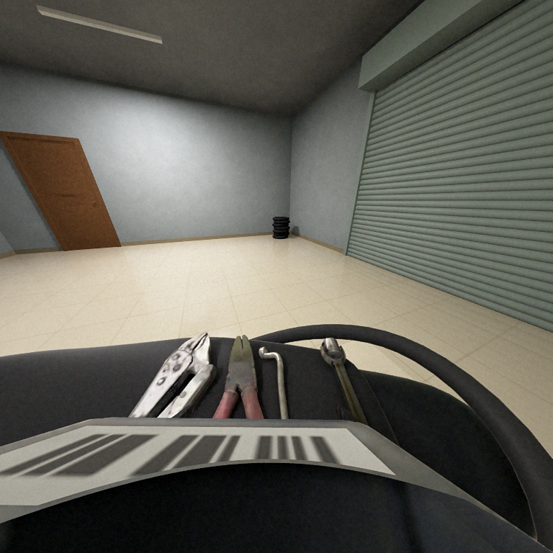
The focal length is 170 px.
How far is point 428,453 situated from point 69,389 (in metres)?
0.44

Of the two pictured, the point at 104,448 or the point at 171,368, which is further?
the point at 171,368

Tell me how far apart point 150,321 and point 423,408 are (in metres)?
1.96

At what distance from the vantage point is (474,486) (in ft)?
0.47

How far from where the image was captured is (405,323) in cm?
153.8

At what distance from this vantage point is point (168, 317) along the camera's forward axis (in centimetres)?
161.8

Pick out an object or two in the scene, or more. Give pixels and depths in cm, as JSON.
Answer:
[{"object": "red-handled pliers", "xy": [245, 374], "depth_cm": 19.4}, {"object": "silver wrench", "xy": [263, 352], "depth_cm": 22.8}, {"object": "silver locking pliers", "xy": [163, 384], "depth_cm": 18.5}]

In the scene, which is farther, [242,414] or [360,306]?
[360,306]

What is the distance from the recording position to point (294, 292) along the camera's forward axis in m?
2.06

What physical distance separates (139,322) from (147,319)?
64 millimetres

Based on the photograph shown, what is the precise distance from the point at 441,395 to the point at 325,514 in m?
0.31

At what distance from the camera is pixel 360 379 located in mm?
204

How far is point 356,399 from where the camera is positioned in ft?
0.57

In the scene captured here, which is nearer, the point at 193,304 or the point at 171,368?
the point at 171,368

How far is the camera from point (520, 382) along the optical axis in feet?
3.41

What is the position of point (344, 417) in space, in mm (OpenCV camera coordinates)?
(42, 88, 103)

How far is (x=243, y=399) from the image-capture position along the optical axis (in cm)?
17.3

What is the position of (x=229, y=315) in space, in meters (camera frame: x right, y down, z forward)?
(-0.474, 0.387, 1.658)
